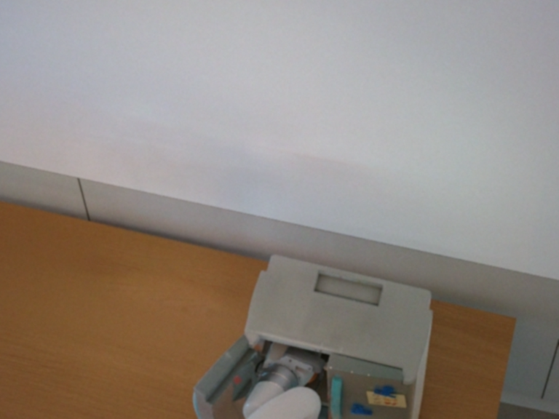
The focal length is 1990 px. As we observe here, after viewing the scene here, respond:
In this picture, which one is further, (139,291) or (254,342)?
(139,291)

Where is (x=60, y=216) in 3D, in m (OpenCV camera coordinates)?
(-0.551, 0.017, 5.005)

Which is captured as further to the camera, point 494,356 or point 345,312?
point 494,356

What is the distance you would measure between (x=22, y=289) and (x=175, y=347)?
41.2cm

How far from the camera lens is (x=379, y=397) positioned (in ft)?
14.114

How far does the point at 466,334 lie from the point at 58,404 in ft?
3.292

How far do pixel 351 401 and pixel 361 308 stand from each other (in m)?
0.239

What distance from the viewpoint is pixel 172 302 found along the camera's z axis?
4.901 metres

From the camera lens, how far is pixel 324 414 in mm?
4560

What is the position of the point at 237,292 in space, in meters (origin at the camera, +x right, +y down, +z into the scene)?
(-0.103, 0.204, 4.909)

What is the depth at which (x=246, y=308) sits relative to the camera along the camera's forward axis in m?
4.890

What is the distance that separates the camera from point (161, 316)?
4.887 meters

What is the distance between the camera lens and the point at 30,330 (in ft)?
16.005

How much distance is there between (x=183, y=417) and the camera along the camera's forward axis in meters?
4.776

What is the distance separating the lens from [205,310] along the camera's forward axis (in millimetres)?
4891

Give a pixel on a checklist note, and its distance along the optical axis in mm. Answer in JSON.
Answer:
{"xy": [401, 401], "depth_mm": 4302}

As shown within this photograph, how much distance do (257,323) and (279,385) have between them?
14.0cm
